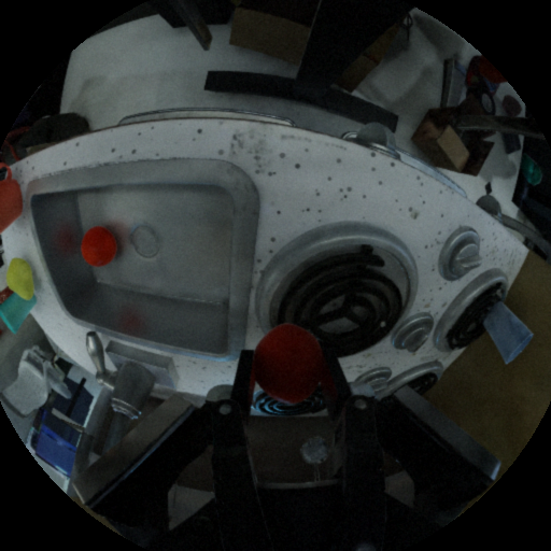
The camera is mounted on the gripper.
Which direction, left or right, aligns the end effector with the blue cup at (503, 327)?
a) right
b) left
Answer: a) right
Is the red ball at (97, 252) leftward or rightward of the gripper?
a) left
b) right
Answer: a) left
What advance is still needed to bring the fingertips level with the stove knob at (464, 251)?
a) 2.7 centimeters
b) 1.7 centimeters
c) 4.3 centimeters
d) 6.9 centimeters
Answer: a) 2.7 centimeters
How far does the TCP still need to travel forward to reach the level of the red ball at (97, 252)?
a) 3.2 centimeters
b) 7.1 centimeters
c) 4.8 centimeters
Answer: b) 7.1 centimeters
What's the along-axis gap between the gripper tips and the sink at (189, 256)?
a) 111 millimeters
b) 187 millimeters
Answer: a) 111 millimeters
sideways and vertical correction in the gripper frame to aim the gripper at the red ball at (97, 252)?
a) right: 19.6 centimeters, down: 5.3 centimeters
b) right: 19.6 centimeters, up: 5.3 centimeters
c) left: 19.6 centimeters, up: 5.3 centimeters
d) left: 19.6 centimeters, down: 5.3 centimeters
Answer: c) left: 19.6 centimeters, up: 5.3 centimeters
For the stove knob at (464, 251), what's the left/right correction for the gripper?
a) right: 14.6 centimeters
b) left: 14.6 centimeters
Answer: a) right: 14.6 centimeters
